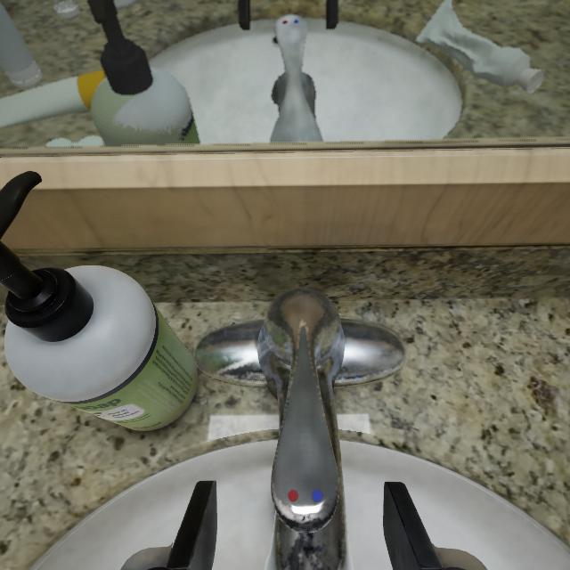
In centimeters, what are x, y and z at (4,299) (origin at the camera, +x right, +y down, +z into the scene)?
(-22.8, 1.2, 30.1)

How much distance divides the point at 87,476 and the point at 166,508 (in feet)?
0.400

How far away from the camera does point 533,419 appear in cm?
26.2

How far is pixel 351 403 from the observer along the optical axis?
26.9cm

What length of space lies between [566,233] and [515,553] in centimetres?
25.7

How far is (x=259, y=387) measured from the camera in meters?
0.274

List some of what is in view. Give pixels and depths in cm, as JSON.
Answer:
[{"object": "silver tap", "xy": [312, 490], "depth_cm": 13.0}, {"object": "soap bottle", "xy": [85, 370], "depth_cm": 15.7}]

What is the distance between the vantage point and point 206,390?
0.275m

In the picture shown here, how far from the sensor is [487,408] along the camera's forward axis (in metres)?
0.266

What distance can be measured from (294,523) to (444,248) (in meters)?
0.183

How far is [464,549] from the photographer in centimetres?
32.5

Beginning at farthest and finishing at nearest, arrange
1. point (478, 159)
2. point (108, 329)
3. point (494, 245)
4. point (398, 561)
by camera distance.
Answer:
point (494, 245), point (478, 159), point (108, 329), point (398, 561)

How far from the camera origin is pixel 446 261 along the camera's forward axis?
0.255 m

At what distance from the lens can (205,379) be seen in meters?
0.279

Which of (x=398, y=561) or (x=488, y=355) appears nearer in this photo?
(x=398, y=561)

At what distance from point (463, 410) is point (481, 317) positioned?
7.8cm

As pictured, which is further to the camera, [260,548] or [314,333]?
[260,548]

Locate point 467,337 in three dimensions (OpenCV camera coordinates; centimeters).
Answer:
(14.3, 4.2, 29.2)
